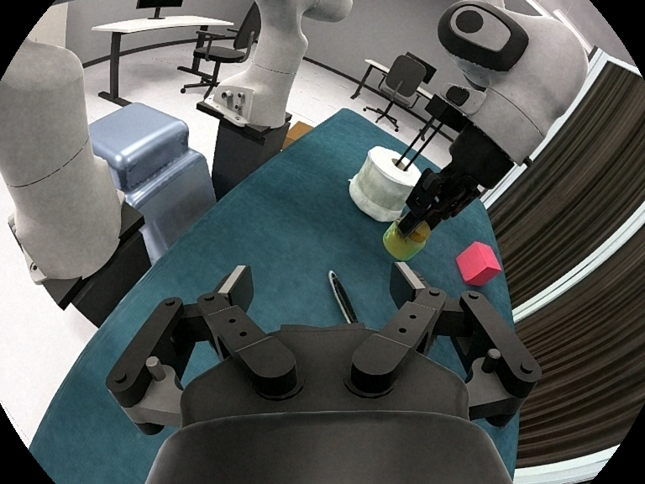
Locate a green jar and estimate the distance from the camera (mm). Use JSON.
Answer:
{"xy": [394, 245], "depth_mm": 343}

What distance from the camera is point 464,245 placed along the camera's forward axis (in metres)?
0.597

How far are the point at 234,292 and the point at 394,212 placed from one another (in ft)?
1.413

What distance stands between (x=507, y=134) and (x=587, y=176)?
0.876 metres

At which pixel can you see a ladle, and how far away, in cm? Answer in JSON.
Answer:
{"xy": [351, 319], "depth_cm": 31.0}

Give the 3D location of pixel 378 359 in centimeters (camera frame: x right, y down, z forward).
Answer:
(1.4, 3.0, 5.7)

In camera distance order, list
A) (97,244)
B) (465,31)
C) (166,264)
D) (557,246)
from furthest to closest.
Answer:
(557,246) > (166,264) > (97,244) > (465,31)

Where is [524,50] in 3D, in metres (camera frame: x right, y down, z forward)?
(0.200, -0.189, 0.133)

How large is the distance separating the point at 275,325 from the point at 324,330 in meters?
0.222

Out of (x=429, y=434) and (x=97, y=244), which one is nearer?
(x=429, y=434)

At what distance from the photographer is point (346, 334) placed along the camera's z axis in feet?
0.265

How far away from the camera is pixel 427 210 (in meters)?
0.285

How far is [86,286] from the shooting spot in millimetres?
203

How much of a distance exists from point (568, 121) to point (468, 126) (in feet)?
3.432

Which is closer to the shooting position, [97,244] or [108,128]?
[97,244]

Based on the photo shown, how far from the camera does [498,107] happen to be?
7.09 inches

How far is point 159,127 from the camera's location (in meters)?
0.373

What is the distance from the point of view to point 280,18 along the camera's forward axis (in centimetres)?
33.7

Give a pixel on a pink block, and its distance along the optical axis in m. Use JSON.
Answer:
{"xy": [473, 262], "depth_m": 0.485}

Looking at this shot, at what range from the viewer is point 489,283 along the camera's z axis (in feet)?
1.787
